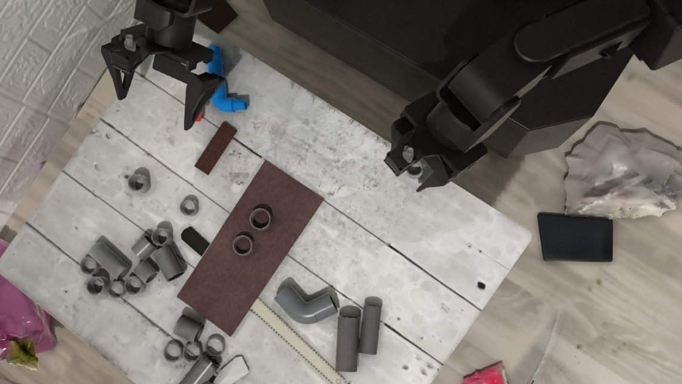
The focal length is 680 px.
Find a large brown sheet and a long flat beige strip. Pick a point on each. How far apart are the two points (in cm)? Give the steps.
Large brown sheet: at (292, 206), depth ≈ 93.6 cm
Long flat beige strip: at (259, 309), depth ≈ 92.7 cm
Gap across the image ≈ 14.7 cm
Depth gap = 93.6 - 92.7 = 0.9 cm
Distance = √(gap across the image² + depth gap²) = √(14.7² + 0.9²) = 14.7 cm
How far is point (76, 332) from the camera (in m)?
0.965
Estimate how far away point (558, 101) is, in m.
0.933
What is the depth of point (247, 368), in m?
0.918
